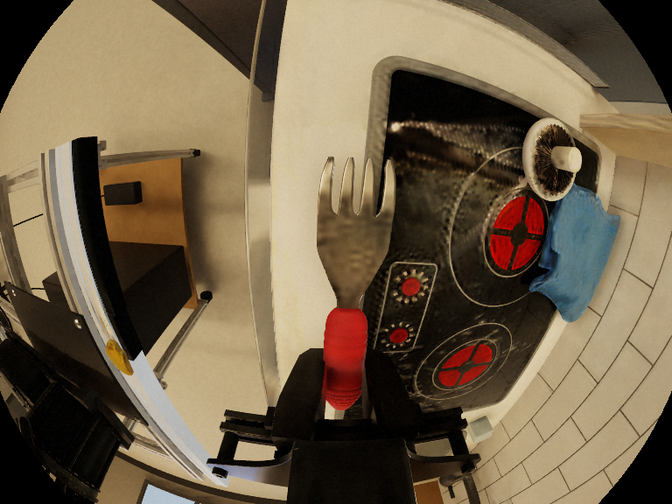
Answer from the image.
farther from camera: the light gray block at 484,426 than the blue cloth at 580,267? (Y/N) Y
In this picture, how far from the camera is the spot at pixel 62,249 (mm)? Around 93 millimeters
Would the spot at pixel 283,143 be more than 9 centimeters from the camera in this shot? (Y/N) Y
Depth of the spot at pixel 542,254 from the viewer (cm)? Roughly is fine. Around 13 centimeters
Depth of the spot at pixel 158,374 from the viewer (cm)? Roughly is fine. Around 18 centimeters
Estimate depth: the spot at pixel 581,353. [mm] Around 145 millimeters
